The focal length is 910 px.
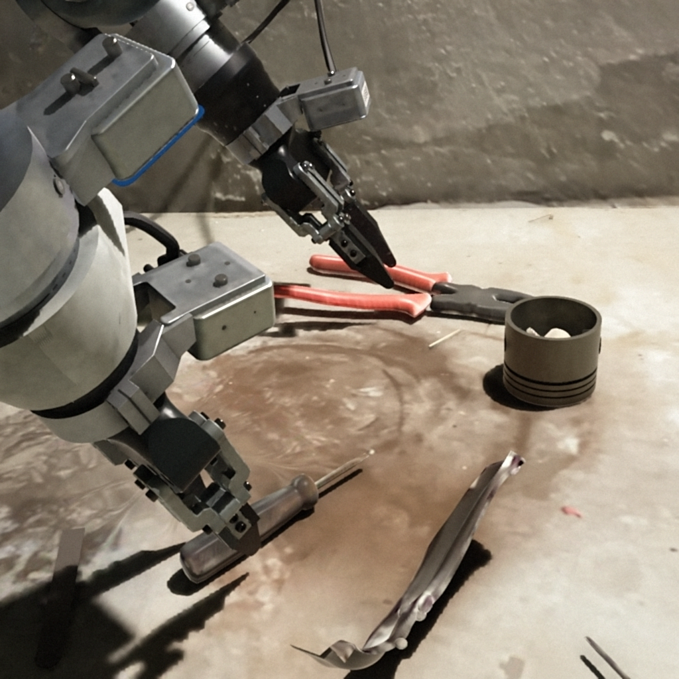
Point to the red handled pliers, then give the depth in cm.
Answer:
(445, 303), 69.9 cm

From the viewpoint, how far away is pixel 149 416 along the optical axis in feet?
1.16

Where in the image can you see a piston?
[550,372]

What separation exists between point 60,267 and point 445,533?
0.26 m

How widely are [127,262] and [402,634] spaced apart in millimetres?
200

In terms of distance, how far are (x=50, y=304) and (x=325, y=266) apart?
0.48 m

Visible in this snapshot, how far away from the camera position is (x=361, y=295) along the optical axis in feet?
2.32

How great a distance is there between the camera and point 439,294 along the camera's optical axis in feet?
2.37

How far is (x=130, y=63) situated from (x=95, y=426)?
0.14 metres

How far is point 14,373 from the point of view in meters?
0.30

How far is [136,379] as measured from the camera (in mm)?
350

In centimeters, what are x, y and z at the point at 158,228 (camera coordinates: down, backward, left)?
(-4.8, -39.5, 7.9)

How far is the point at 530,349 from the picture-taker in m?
0.58

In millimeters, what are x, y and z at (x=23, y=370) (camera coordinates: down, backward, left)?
(11, -305, 106)

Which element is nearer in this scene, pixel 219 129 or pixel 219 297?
pixel 219 297

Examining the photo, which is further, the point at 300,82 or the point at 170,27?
the point at 300,82

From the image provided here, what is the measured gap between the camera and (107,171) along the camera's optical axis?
315mm

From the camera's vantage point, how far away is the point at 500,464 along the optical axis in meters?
0.47

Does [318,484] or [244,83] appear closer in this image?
[318,484]
